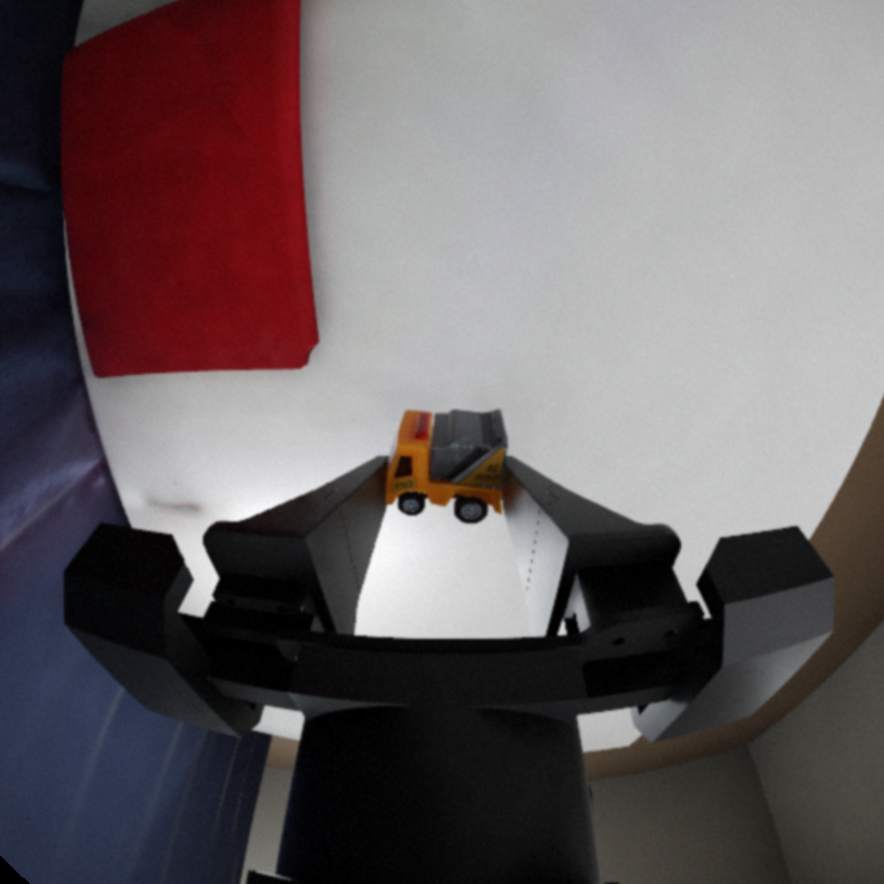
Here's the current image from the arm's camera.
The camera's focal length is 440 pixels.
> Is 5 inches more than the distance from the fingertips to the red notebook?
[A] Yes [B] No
B
